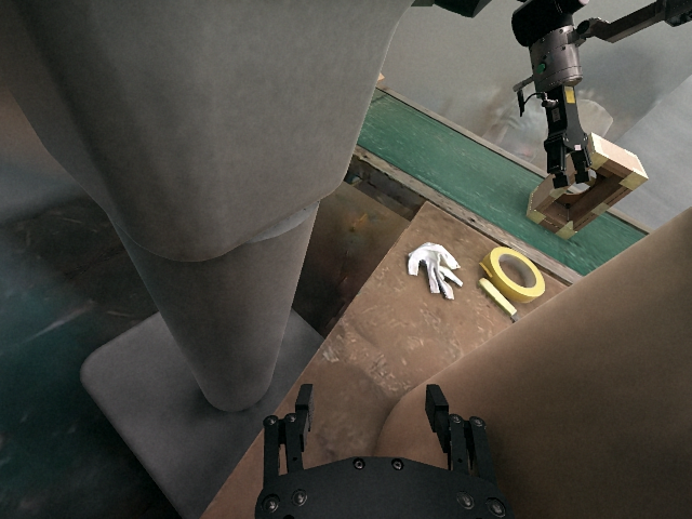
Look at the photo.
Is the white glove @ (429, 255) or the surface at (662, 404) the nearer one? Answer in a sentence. When the white glove @ (429, 255) and the surface at (662, 404) are compared by distance to the camera, the closer is the surface at (662, 404).
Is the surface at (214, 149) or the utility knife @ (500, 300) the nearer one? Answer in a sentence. When the surface at (214, 149) and the utility knife @ (500, 300) are compared by distance to the camera, the closer is the surface at (214, 149).
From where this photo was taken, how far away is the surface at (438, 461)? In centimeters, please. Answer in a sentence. The range from the camera to the surface at (438, 461) is 17.2 cm.
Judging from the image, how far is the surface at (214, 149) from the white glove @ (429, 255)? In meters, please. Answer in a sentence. A string stretched from the surface at (214, 149) to the white glove @ (429, 255) would measure 0.416 m.
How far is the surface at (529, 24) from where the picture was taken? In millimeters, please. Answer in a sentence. The estimated depth of the surface at (529, 24) from the camera is 412 mm.
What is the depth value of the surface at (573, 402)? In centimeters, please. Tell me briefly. The depth of the surface at (573, 402) is 10.2 cm.
